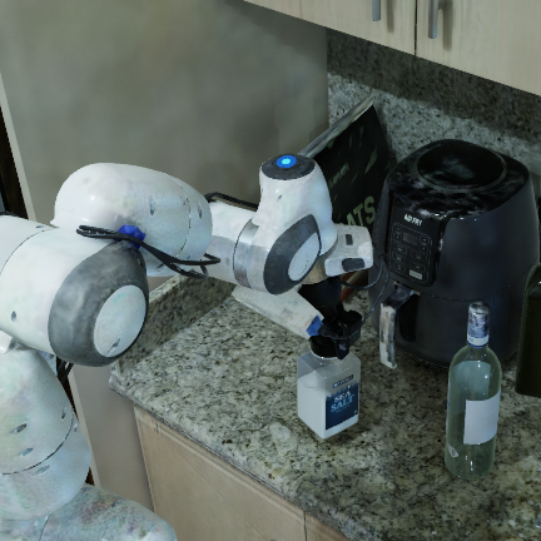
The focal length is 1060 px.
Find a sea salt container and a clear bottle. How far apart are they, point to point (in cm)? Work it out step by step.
Sea salt container: at (331, 398), depth ~ 158.3 cm
Clear bottle: at (471, 376), depth ~ 147.4 cm
Gap in the image plane ~ 20.3 cm
Depth gap = 158.3 - 147.4 = 10.9 cm
Total distance = sqrt(gap in the image plane**2 + depth gap**2) = sqrt(20.3**2 + 10.9**2) = 23.0 cm
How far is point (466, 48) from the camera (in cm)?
136.7
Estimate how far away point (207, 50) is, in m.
1.697
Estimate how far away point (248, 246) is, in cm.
129.4
